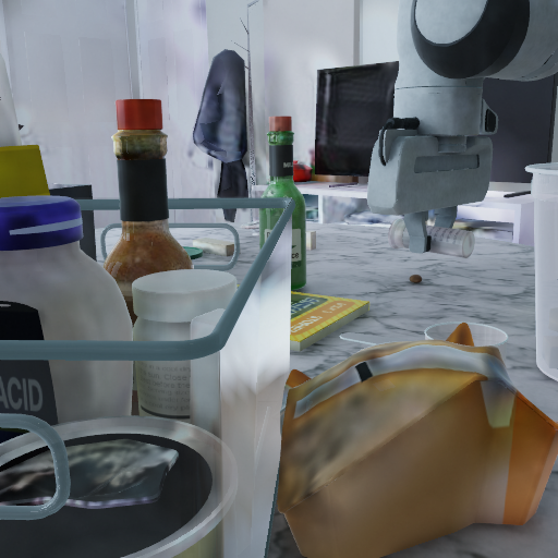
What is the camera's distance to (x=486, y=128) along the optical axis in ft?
2.245

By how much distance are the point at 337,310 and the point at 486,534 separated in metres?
0.311

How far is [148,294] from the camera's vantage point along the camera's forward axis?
0.894 ft

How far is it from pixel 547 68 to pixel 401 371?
44.3cm

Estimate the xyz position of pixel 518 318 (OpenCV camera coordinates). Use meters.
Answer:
(0.208, 0.035, 0.561)

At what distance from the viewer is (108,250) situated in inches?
36.67

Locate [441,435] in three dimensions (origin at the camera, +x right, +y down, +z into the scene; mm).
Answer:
(62, 60, 247)

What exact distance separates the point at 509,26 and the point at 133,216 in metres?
0.340

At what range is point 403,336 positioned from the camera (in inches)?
20.49

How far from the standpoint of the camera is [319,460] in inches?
9.45

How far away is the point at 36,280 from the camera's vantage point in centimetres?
21.8

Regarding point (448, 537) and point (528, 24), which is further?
point (528, 24)

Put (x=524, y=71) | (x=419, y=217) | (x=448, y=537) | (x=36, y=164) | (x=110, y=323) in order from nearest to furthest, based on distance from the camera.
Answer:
(x=110, y=323) → (x=448, y=537) → (x=36, y=164) → (x=524, y=71) → (x=419, y=217)

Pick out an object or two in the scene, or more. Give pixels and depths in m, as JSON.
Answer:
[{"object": "book", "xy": [328, 315], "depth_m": 0.549}, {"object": "white tube", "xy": [450, 237], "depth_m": 0.669}, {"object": "orange snack bag", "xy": [395, 408], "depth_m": 0.241}]

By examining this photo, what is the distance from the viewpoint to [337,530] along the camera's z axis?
0.778 ft

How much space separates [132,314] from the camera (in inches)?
12.77

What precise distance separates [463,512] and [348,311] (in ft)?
0.993

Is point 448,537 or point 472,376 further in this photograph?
point 448,537
